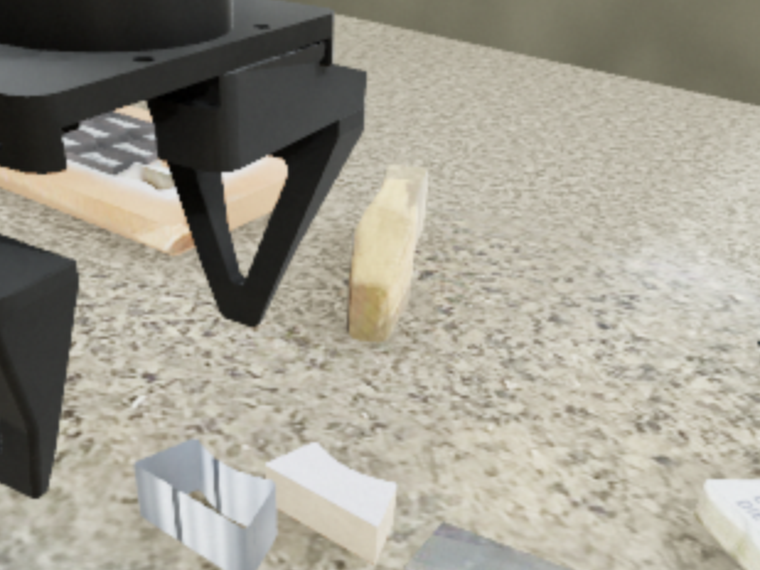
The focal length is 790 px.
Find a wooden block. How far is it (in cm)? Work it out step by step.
Location: (389, 269)
Opposite edges: (351, 246), (412, 258)
Apparent size = sqrt((412 - 351)^2 + (258 - 246)^2) = 62 px
Actual size ≈ 3.0 cm
Depth = focal length * actual size / apparent size = 790 * 3.0 / 62 = 38.2 cm
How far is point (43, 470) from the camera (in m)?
0.181
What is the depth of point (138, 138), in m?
0.545
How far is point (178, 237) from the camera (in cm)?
44.2
